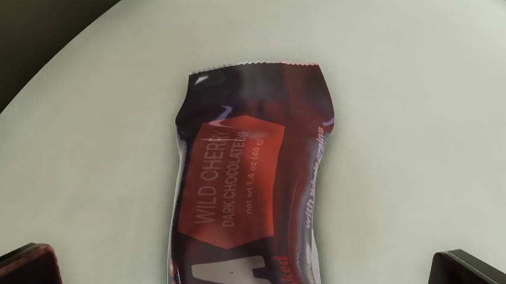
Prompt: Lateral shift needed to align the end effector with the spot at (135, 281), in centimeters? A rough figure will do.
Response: 4 centimeters to the left.

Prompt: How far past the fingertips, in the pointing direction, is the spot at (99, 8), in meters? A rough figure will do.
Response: Around 0.08 meters.

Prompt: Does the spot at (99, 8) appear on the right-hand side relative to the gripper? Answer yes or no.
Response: No.

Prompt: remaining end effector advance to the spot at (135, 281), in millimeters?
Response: Around 12 millimeters.

